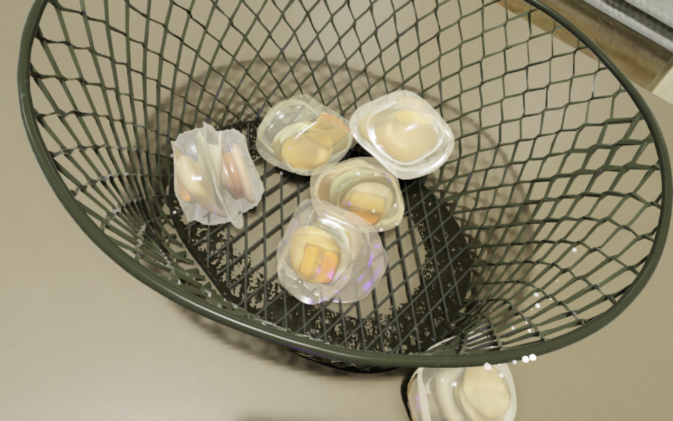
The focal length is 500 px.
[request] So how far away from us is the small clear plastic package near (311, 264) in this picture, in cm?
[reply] 20.5 cm
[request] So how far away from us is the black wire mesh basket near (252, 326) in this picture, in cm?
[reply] 11.0 cm
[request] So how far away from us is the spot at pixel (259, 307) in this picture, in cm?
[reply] 22.2 cm
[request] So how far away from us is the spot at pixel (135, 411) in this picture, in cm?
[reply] 19.0 cm
